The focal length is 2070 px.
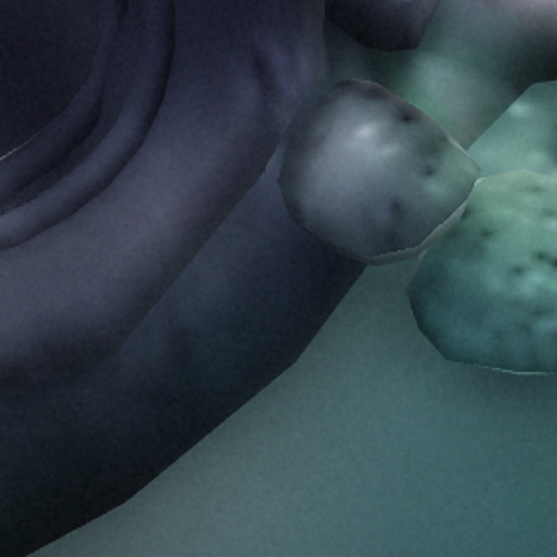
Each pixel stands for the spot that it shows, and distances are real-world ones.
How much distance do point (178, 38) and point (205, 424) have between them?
0.179ft

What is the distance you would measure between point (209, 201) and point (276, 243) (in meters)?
0.018

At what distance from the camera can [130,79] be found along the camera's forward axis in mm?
287

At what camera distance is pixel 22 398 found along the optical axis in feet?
0.916

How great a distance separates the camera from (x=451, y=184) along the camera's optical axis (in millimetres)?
297

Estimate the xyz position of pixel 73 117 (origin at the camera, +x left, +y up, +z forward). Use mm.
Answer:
(28, 22, 281)

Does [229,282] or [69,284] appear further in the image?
[229,282]

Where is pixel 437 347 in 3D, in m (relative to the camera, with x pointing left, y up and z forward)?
(-0.023, -0.010, 0.296)

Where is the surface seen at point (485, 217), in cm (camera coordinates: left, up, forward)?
(-3.1, 0.9, 30.7)

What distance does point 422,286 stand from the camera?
0.301 m

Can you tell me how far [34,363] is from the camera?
27.6 cm

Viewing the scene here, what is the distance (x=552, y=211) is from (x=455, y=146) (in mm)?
19

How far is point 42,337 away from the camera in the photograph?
0.904 feet

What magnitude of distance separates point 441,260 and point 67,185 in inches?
2.29

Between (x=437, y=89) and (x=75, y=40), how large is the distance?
70 millimetres

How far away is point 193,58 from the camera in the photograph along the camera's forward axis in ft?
0.959

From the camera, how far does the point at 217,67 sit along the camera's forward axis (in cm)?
29.3

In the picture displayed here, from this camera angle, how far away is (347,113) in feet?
1.020

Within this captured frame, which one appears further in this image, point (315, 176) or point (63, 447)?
point (315, 176)
